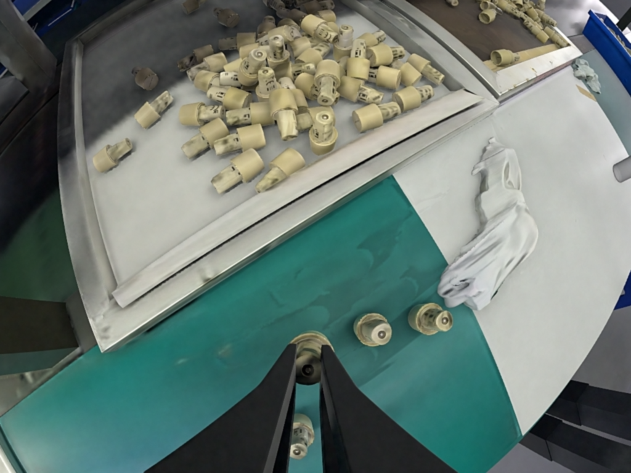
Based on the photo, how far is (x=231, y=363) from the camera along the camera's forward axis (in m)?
0.182

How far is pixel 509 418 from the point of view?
174mm

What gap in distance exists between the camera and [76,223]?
179 mm

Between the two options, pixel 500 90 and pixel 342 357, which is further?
pixel 500 90

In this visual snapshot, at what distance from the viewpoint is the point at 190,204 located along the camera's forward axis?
7.95 inches

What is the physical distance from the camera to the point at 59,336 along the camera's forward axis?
15.6 centimetres

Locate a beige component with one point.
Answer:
(238, 101)

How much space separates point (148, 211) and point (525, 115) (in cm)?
41.2

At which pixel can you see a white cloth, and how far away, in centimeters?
(467, 281), 18.5 centimeters

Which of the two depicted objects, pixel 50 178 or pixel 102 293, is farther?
pixel 50 178

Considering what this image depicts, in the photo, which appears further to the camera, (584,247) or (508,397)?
(584,247)

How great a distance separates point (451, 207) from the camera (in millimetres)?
213

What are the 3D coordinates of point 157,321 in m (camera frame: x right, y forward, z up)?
(-0.118, 0.178, -0.064)

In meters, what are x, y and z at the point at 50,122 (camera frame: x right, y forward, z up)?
(-0.398, 0.256, 0.171)

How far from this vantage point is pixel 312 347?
0.348 feet

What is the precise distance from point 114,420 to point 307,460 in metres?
0.172

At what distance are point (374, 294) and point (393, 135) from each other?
11.7 centimetres

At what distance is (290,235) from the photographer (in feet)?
0.638

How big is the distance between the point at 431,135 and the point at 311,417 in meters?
0.239
